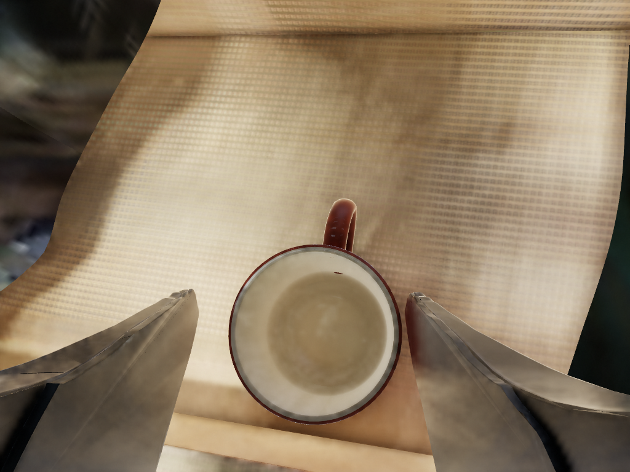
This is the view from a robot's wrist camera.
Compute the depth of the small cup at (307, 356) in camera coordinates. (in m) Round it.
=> 0.19 meters.
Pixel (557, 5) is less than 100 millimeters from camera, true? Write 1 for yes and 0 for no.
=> 0
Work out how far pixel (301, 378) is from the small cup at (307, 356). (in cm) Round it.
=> 1 centimeter.
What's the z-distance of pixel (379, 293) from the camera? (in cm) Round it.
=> 16 centimeters.
